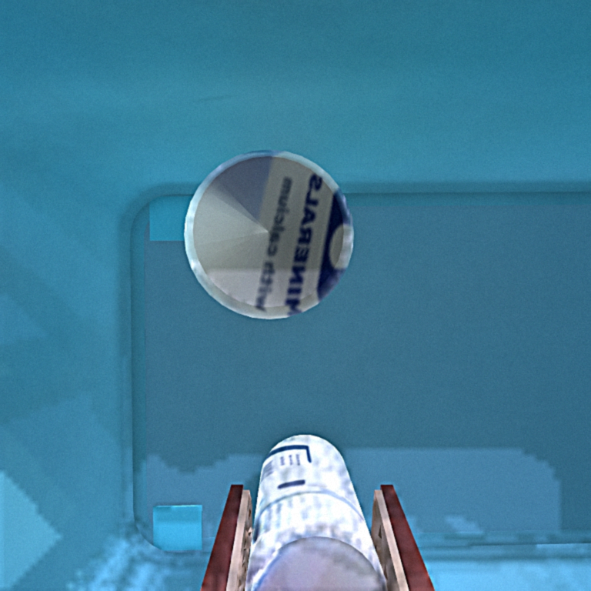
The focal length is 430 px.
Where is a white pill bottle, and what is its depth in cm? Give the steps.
Pixel: (280, 205)
Edges: (231, 310), (306, 158)
Span in the image = √((306 − 231)² + (310 − 158)²) = 169 px
Physical span ≈ 4.1 cm
Distance = focal length × physical span / span in the image = 430 × 4.1 / 169 = 10.4 cm
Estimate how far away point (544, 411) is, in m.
0.20
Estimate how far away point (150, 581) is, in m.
0.18
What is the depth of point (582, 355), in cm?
20.2
